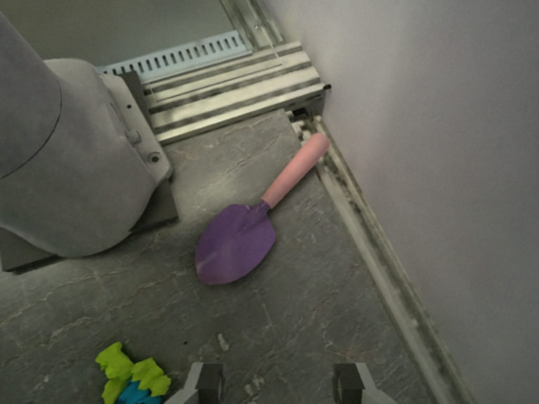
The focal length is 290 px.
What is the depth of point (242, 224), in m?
0.304
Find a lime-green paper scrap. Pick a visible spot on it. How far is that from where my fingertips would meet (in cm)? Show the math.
Where the fingertips would meet: pixel (278, 372), depth ≈ 13.9 cm
Lime-green paper scrap: pixel (141, 369), depth ≈ 25.4 cm
Ahead = object depth − fingertip depth = 25.4 − 13.9 = 11.5 cm
Right of the fingertips ≈ -11.8 cm
Down from the fingertips ≈ 6.6 cm
Total distance = √(ahead² + right² + down²) = √(11.5² + (-11.8)² + 6.6²) = 17.7 cm
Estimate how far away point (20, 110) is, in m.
0.157
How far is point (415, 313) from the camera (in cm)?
35.4
